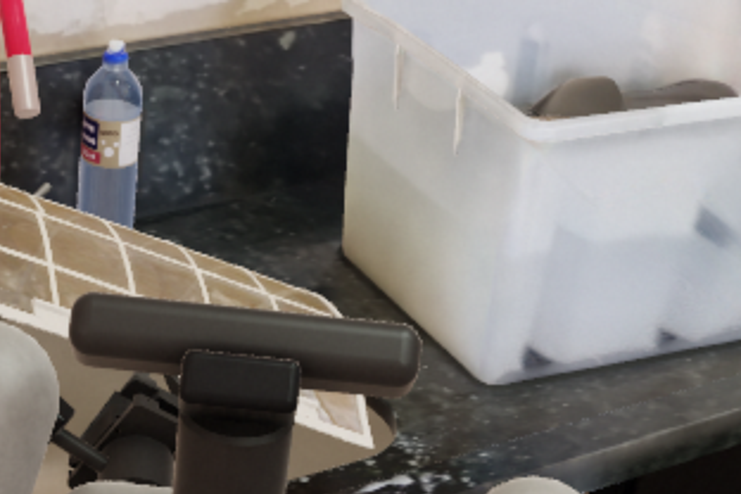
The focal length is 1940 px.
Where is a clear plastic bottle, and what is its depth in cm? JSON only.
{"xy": [122, 110], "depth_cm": 191.8}
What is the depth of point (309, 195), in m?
2.178
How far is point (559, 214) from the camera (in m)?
1.754
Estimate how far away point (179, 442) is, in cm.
100.5
